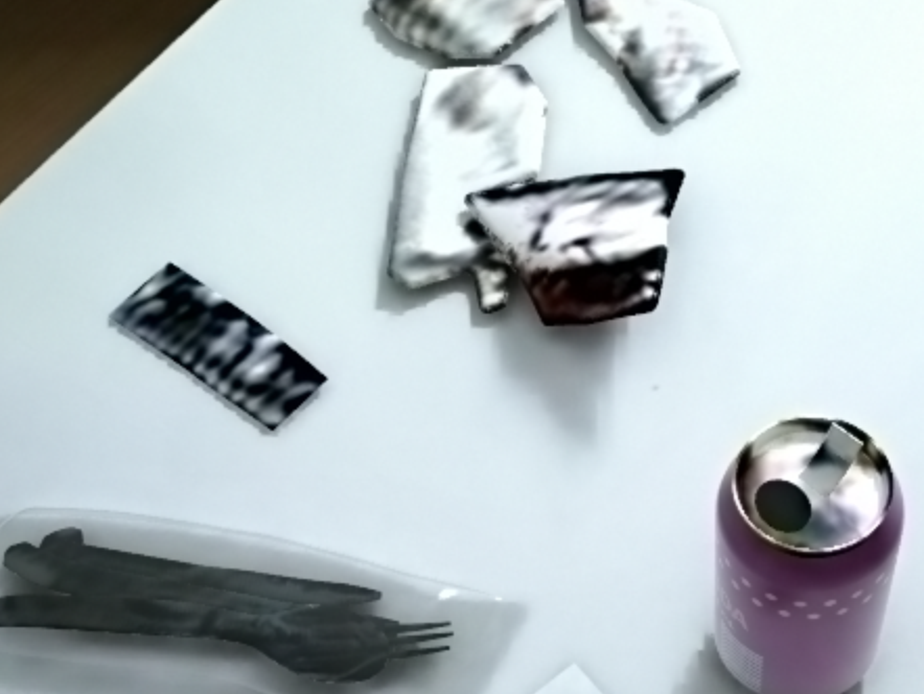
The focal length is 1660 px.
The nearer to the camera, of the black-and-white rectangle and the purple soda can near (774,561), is the purple soda can.
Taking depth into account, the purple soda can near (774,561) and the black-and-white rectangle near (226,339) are 13 in apart.
